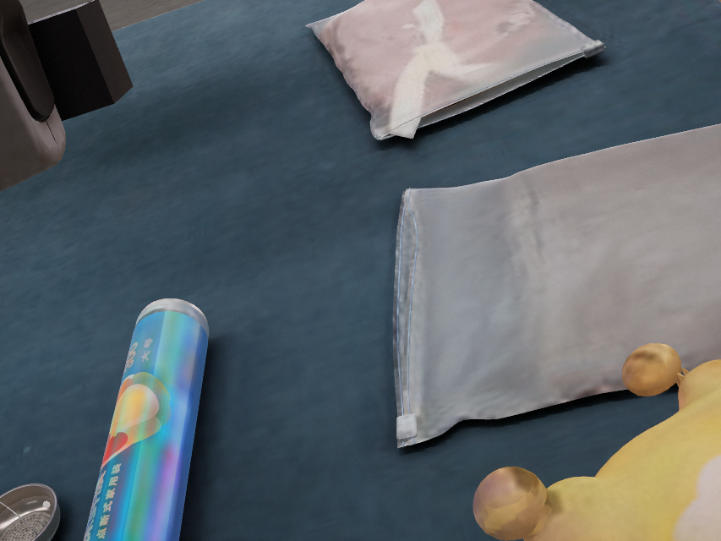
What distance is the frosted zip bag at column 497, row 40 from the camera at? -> About 829 mm.
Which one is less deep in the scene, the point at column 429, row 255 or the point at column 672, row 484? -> The point at column 672, row 484 is closer to the camera.
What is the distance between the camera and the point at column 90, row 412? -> Around 643 mm.
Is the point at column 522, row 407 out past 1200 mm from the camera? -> no
